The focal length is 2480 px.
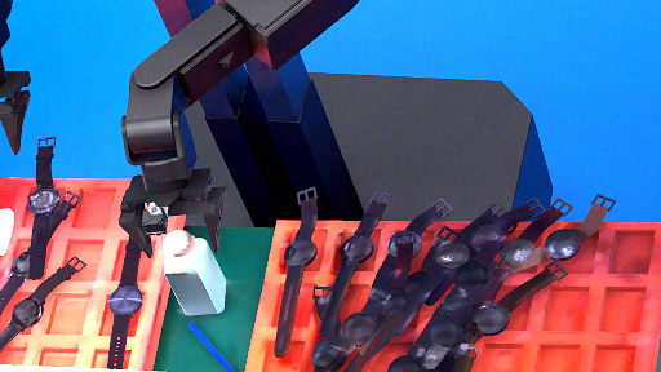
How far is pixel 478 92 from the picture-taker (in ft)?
12.837

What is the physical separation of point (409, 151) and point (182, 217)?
67.9 cm

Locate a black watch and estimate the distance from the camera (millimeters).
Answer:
(439, 332), 3060 millimeters

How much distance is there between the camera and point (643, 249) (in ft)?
10.129

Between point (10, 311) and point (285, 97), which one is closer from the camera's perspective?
point (10, 311)

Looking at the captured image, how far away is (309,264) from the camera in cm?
317.2

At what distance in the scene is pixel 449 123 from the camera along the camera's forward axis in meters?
3.891

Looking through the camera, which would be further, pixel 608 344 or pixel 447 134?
pixel 447 134

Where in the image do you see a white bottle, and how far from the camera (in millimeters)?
(196, 279), 3131 millimeters

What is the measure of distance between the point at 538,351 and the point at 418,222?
0.251 m

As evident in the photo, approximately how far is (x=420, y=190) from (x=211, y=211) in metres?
0.814

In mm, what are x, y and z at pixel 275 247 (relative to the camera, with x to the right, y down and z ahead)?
(-71, 79, 3204)

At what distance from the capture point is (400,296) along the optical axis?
3102 mm

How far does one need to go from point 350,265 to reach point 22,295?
1.462 feet

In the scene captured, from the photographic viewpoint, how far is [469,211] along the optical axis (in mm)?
3788

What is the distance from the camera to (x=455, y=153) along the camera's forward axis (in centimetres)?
385.6

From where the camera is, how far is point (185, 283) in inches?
123.60

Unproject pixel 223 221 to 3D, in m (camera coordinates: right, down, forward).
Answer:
(-0.167, 0.056, 3.883)
